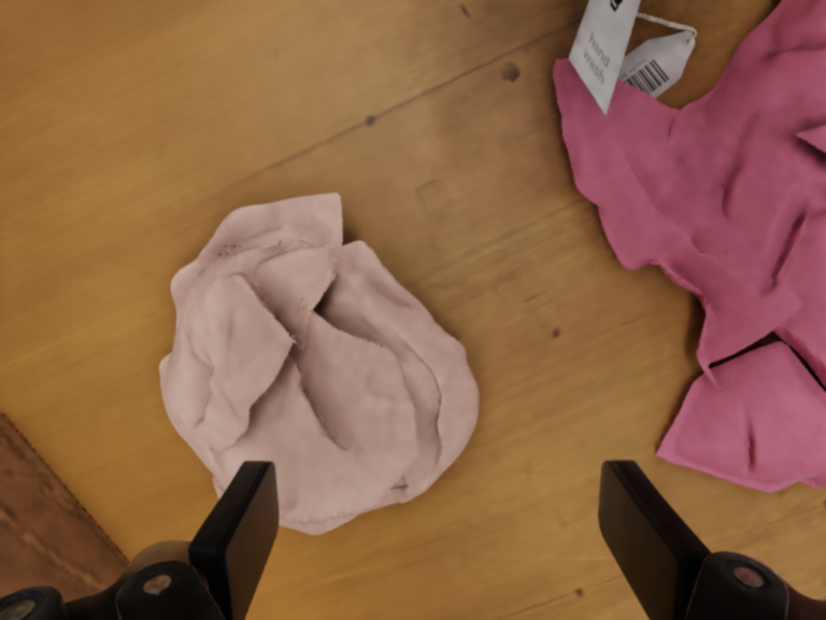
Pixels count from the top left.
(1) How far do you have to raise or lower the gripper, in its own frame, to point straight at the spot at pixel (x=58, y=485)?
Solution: Down by 9.2cm.
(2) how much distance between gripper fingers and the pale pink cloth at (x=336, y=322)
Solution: 9.6cm.
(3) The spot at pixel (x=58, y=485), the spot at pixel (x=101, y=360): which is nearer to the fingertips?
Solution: The spot at pixel (x=101, y=360).
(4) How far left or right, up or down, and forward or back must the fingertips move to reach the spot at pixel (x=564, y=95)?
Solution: Right by 6.3cm; up by 11.9cm; forward by 11.8cm.
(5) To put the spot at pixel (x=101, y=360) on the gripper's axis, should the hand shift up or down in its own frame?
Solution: Down.
